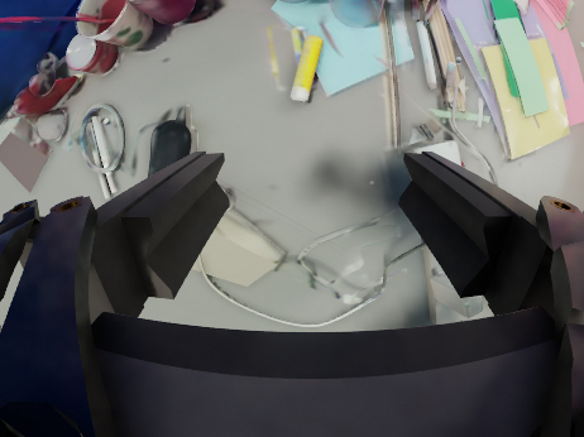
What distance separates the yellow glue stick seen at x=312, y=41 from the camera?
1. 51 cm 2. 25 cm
2.

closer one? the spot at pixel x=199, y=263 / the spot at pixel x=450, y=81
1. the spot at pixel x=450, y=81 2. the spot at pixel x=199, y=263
1.

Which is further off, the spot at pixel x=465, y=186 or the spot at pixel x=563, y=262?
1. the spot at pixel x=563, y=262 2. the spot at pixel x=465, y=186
2.

